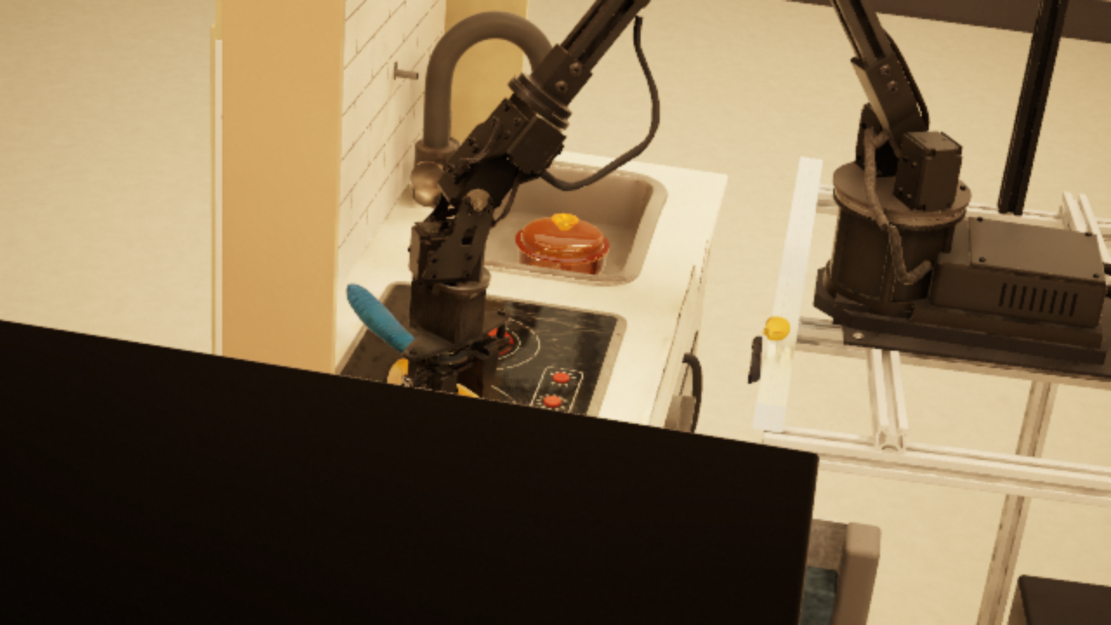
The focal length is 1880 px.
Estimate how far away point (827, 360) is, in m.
2.926
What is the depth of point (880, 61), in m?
1.283
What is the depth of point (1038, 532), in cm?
253.0
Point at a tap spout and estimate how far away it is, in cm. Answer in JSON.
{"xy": [433, 113], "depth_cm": 161.5}
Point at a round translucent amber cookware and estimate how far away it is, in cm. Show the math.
Location: (575, 247)
Edge pixels: (516, 237), (605, 237)
Apparent size = 605 - 516 = 89 px
Real size ≈ 8.1 cm
Distance from the camera = focal length × real size / apparent size = 1880 × 8.1 / 89 = 171.1 cm
